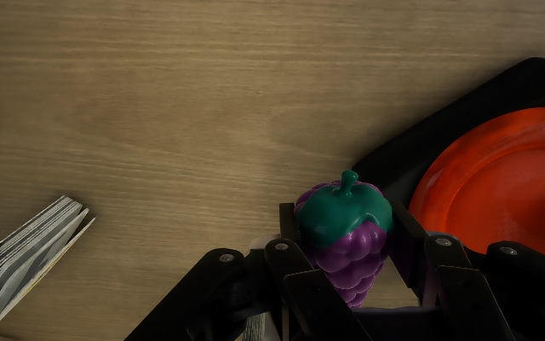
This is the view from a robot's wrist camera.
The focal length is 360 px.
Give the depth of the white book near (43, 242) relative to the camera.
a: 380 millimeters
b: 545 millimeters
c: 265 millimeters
c

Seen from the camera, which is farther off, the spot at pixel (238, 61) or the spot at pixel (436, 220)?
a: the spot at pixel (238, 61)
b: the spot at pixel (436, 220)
a

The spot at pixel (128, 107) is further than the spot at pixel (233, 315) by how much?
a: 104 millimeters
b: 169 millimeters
b

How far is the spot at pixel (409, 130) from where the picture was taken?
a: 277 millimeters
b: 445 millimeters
a

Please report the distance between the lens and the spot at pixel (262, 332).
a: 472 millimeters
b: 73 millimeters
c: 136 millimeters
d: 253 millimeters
d

